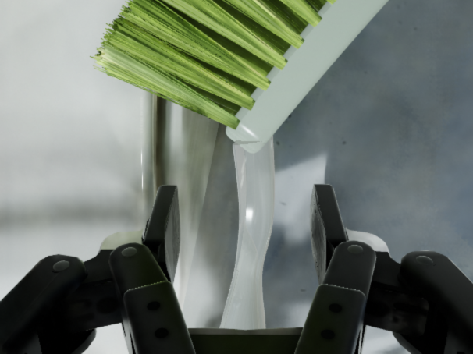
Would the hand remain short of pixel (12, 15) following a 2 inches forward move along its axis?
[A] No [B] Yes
B
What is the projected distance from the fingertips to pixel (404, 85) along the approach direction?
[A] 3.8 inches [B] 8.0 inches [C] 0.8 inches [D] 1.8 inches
C
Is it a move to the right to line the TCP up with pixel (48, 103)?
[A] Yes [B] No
B
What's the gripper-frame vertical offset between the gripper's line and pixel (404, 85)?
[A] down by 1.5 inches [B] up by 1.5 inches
B
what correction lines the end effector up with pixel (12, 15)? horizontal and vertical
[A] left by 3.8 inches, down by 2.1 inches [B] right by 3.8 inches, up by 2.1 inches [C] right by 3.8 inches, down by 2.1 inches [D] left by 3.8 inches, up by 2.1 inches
D
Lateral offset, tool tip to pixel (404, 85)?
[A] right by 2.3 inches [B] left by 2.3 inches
A
